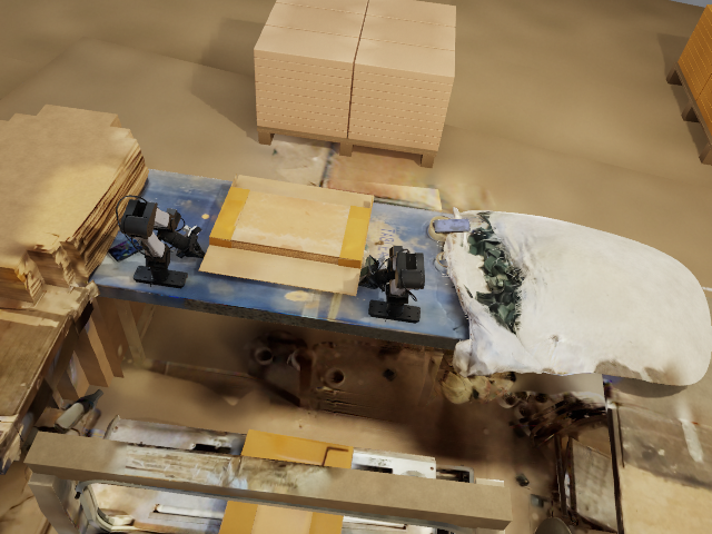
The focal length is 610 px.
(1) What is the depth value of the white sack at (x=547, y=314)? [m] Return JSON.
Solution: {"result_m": 2.20}
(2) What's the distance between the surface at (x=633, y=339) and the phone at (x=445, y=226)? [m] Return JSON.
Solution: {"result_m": 0.87}
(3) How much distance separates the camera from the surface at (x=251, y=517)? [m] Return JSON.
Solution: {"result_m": 1.66}
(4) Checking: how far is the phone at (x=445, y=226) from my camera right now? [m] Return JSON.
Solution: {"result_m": 2.65}
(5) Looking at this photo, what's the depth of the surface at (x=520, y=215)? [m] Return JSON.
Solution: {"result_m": 2.70}
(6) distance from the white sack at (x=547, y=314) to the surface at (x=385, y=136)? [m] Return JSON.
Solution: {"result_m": 2.14}
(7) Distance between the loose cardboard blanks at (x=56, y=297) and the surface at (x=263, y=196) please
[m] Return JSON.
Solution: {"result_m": 0.91}
